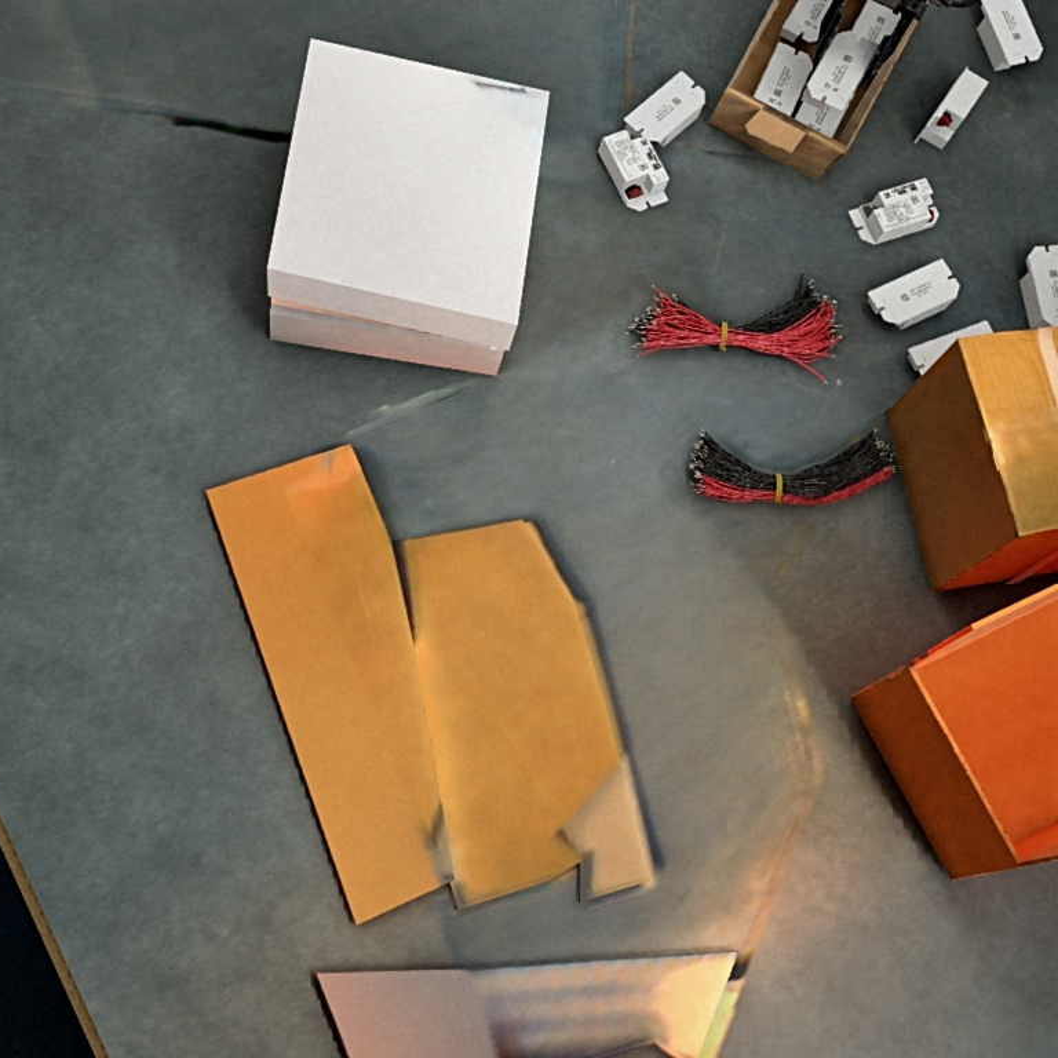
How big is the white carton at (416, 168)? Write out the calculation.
Real span ≈ 23.1 cm
Edges: (383, 322), (439, 67)
Span in pixels = sqrt((439 - 383)^2 + (322 - 67)^2) = 261 px
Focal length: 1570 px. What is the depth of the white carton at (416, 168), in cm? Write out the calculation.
Distance = focal length * real span / span in pixels = 1570 * 23.1 / 261 = 139.0 cm
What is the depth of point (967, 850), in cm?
128.8
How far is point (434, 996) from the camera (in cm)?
128.4
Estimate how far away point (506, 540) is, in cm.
140.9
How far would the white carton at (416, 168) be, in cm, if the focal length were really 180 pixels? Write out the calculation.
Distance = focal length * real span / span in pixels = 180 * 23.1 / 261 = 15.9 cm
